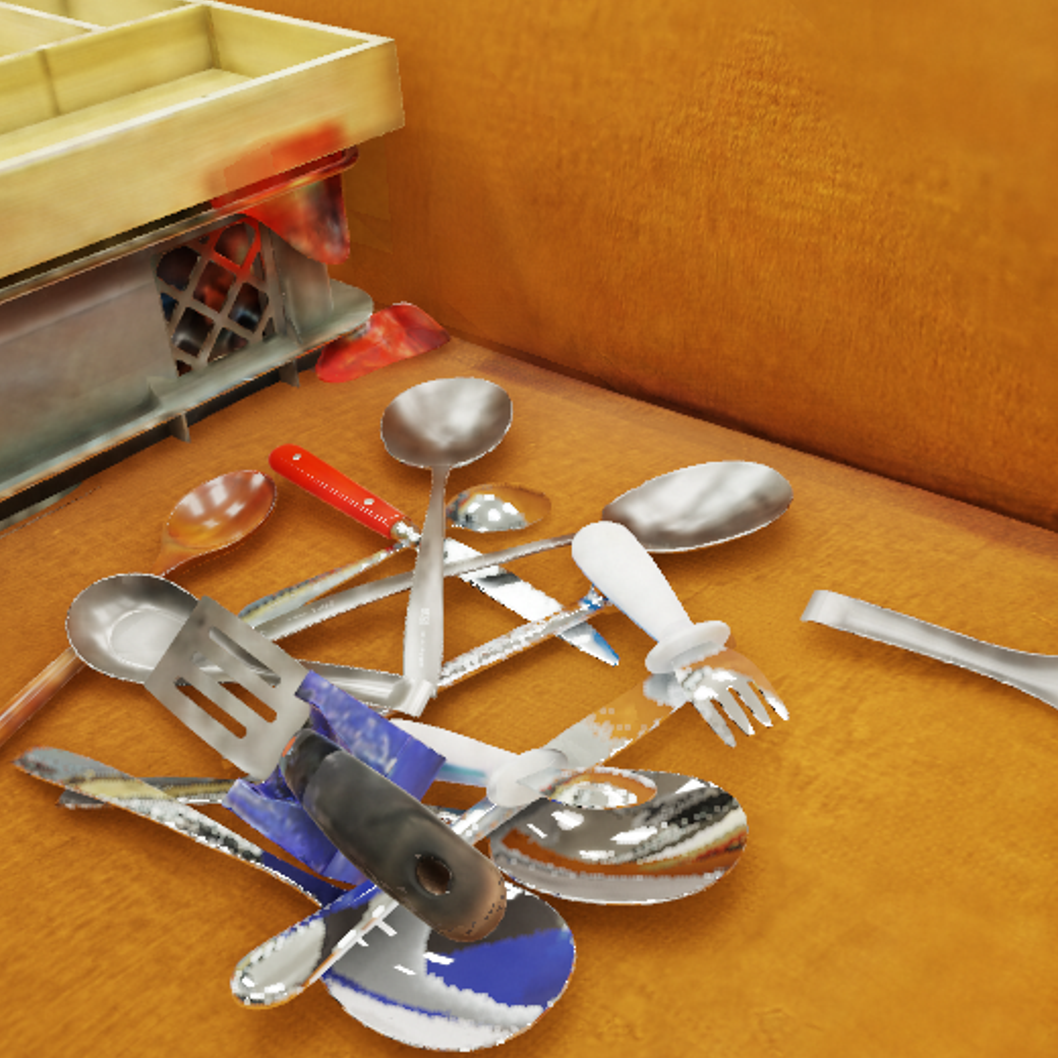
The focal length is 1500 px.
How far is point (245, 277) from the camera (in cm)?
73.7
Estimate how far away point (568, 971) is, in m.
0.41
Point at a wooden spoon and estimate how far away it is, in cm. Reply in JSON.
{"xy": [210, 523], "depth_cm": 65.1}
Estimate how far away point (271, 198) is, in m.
0.71
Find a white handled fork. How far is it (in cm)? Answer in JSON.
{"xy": [682, 643], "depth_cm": 52.3}
